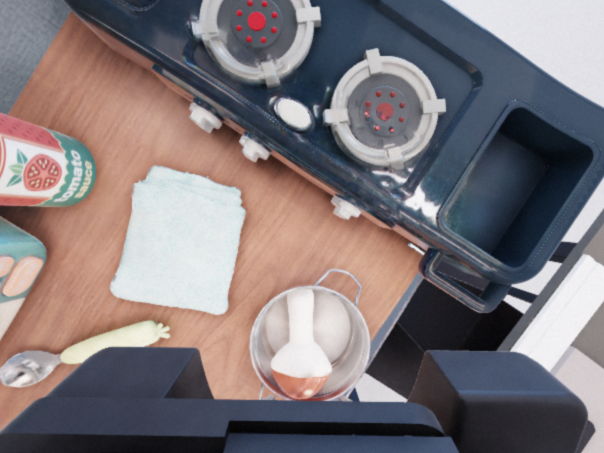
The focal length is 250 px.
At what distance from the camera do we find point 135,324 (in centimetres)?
22.7

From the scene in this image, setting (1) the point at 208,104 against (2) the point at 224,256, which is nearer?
(1) the point at 208,104

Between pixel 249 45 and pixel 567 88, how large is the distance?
0.785ft

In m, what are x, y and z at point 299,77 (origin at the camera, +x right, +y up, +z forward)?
(-0.002, 0.112, 0.186)

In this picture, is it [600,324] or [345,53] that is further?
[600,324]

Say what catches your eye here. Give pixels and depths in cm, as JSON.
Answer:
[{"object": "light teal cloth", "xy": [167, 204], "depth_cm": 21.9}, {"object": "spoon", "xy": [17, 368], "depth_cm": 23.0}, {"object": "mushroom", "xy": [302, 361], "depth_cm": 19.3}, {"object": "dark navy toy stove", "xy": [417, 97], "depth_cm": 18.4}]

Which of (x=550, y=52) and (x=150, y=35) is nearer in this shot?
(x=150, y=35)

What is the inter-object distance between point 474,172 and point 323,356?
0.205 meters

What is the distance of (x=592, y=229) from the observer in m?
0.249

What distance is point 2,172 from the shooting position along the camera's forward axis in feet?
0.516

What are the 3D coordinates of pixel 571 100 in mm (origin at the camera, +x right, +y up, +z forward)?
(202, 95, 186)

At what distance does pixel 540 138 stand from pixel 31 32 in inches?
17.22

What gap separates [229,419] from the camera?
33 millimetres

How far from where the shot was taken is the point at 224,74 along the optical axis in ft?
0.608

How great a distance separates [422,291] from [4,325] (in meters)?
0.707

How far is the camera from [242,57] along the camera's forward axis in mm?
181

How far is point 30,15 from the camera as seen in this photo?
0.676 feet

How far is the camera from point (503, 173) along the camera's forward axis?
0.719 ft
